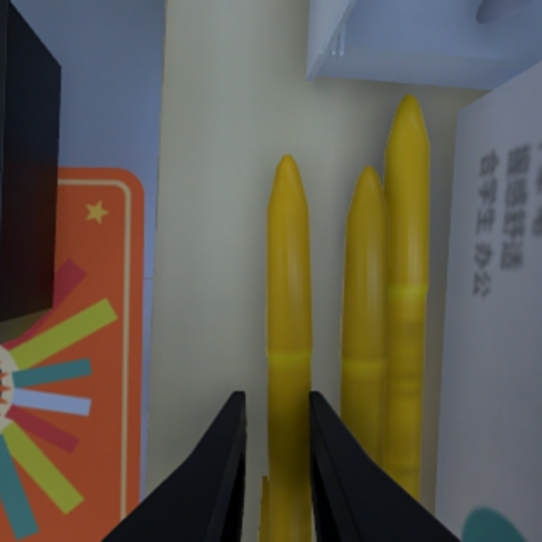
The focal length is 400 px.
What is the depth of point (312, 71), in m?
0.104
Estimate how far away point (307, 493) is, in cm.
10.4
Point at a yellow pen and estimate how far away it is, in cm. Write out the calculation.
Location: (283, 424)
Edges: (266, 348), (313, 348)
Span in pixels = 313 - 266 = 47 px
Real span ~ 1.2 cm
Depth = focal length * real span / span in pixels = 400 * 1.2 / 47 = 10.2 cm
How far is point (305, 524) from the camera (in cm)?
10.3
